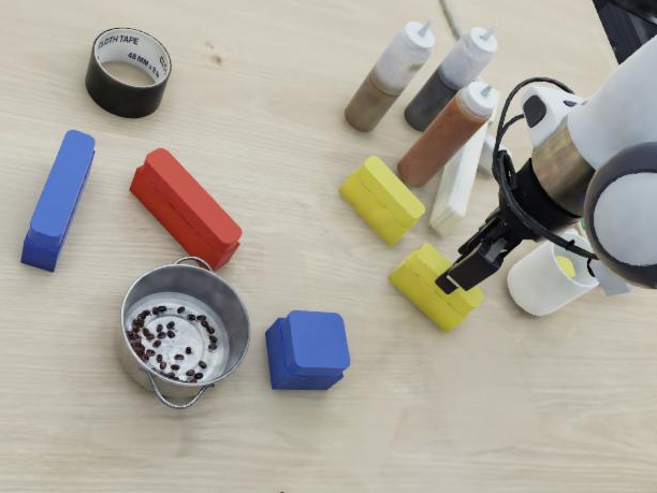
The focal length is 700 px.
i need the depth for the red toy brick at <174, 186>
About 68.7 cm.
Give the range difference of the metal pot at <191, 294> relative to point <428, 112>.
About -27.0 cm.
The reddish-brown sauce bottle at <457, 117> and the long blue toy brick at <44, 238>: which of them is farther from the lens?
The reddish-brown sauce bottle.
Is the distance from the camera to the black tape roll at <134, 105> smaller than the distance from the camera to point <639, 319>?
Yes.
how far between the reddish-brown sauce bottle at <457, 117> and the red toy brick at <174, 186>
About 34.5 cm.
